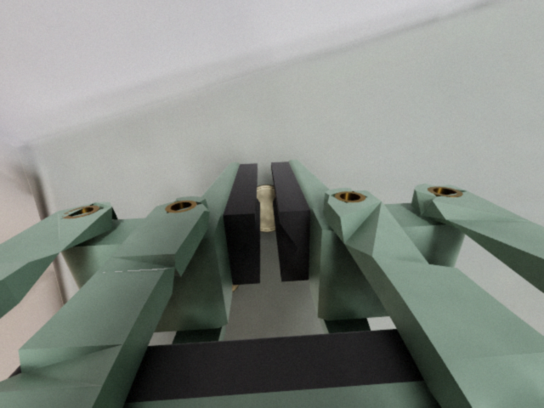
Tell me how far into the scene the spot at pixel (44, 181) sits, measured from the camera.

132 millimeters.

Say the depth of the spot at pixel (257, 200).

107 millimeters.

Is the spot at pixel (532, 8) less than 55 millimeters out from the lens? Return a boolean.

False

Estimate, in the real 3D scene, the distance from the spot at pixel (44, 181) to the spot at pixel (531, 138).

277 millimeters.

